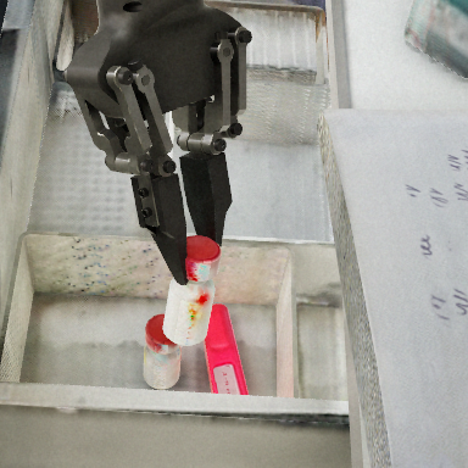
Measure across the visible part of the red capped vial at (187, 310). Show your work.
Real size ≈ 2.3 cm
Edge pixels: (165, 307), (210, 314)
Size in the image = √((210 - 165)² + (314 - 307)²) = 46 px
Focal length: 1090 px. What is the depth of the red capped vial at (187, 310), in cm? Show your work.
Depth = focal length × real size / size in the image = 1090 × 2.3 / 46 = 54.5 cm
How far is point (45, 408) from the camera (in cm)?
56.0
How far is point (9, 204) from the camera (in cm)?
68.1
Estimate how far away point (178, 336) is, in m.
0.567
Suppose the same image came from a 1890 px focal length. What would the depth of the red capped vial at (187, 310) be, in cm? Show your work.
Depth = focal length × real size / size in the image = 1890 × 2.3 / 46 = 94.5 cm
